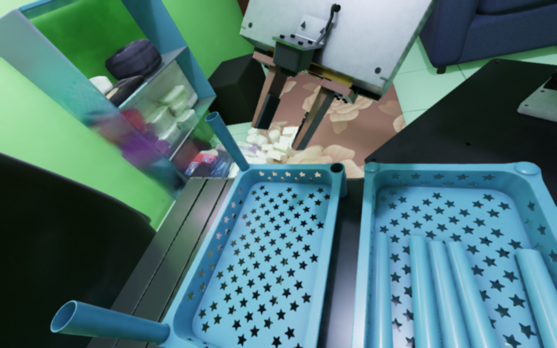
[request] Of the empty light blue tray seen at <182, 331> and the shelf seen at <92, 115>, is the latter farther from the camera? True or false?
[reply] True.
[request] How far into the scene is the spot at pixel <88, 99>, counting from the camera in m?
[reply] 0.778m, roughly.
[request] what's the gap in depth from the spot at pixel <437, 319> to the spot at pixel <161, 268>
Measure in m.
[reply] 0.189m, approximately.
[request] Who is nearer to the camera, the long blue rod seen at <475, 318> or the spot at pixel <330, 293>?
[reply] The long blue rod seen at <475, 318> is nearer the lens.
